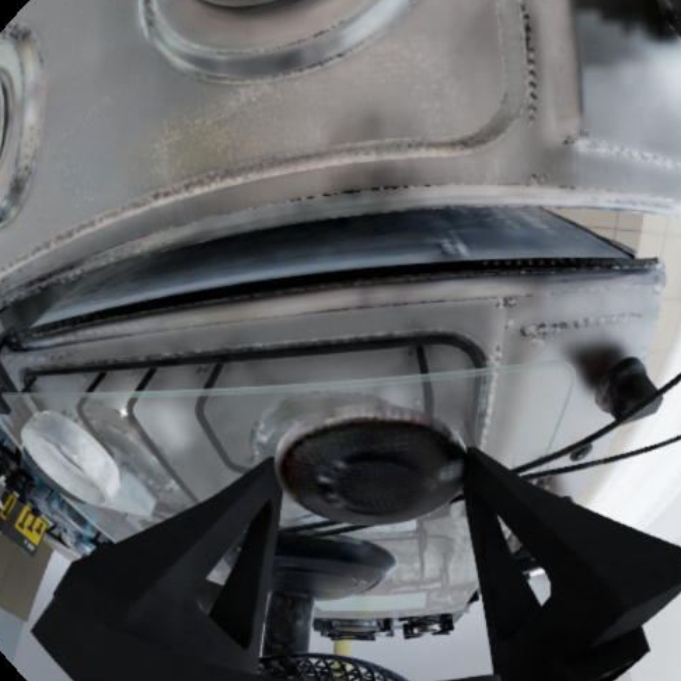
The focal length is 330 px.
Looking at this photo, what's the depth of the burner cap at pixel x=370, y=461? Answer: ~9.2 cm
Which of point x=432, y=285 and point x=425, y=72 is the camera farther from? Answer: point x=432, y=285
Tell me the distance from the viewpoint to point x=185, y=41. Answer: ~8.6 cm
